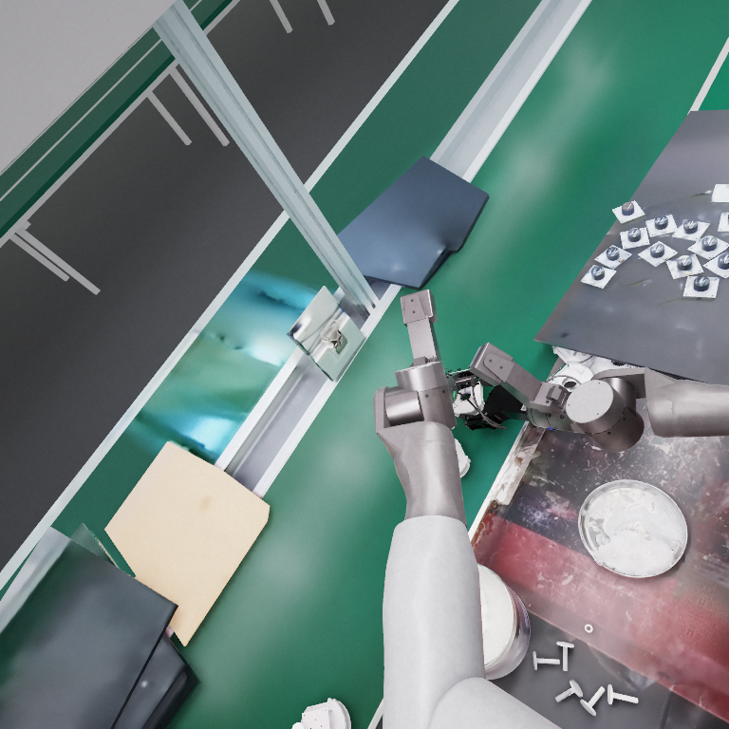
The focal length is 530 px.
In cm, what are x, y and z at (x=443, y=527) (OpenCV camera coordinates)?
(7.5, 15.4, 49.8)

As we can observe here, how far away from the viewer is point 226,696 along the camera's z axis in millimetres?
856

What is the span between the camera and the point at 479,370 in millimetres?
734

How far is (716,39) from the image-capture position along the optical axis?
118.9 cm

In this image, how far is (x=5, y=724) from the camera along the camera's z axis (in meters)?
0.974

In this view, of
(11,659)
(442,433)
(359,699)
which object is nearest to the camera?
(442,433)

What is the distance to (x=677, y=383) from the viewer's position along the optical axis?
63.5 centimetres

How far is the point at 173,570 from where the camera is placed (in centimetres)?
102.9

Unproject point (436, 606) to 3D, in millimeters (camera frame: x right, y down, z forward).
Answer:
(61, 205, 447)

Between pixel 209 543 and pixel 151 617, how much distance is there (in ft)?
0.514

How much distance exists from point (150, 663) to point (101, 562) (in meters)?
0.269

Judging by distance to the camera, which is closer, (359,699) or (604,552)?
(604,552)

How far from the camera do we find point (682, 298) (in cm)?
81.8

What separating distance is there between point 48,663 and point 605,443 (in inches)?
42.54

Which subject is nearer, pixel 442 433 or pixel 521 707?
pixel 521 707

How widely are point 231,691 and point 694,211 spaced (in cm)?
111.9

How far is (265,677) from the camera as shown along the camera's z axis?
33.27 inches
